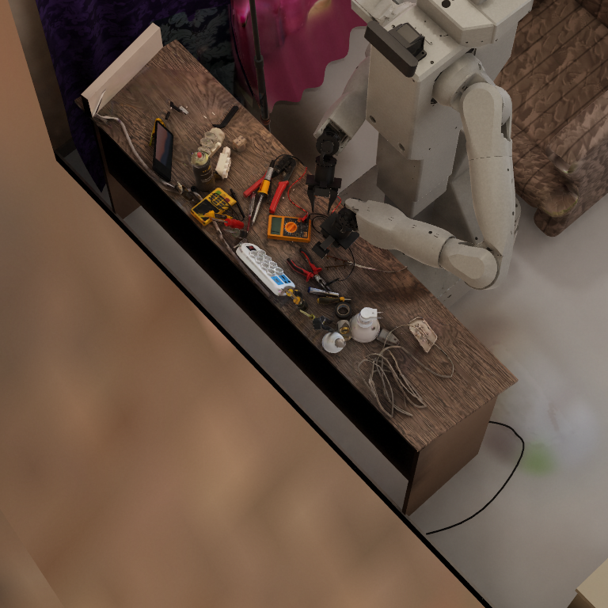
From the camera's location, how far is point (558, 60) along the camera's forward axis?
5155 millimetres

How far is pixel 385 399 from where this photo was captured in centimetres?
435.6

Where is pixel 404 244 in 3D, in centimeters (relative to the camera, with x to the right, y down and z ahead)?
(27.1, -16.2, 416.1)

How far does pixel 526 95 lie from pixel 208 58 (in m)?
1.15

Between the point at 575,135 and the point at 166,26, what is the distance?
139.8cm

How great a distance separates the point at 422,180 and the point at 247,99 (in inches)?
48.40

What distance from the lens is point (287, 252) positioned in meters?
4.54

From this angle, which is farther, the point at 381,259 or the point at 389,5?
the point at 381,259

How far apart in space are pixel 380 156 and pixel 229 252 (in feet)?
1.80

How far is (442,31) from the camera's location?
4.01 m

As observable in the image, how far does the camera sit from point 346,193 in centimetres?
517.1

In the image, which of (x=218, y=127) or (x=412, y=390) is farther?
(x=218, y=127)

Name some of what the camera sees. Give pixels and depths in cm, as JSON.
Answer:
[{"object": "white power strip", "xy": [271, 279], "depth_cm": 440.9}, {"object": "spray can", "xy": [205, 173], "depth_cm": 451.4}, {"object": "smartphone", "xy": [165, 155], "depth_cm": 463.6}, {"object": "yellow multimeter", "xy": [286, 226], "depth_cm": 454.7}, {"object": "yellow handheld gadget", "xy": [195, 211], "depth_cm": 456.7}]

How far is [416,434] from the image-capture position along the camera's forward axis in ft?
14.16

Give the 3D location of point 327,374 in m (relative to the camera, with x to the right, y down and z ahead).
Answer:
(0.070, 0.209, 4.585)

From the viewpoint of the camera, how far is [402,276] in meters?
4.51

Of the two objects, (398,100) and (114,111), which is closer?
(398,100)

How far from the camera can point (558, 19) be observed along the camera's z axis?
17.127ft
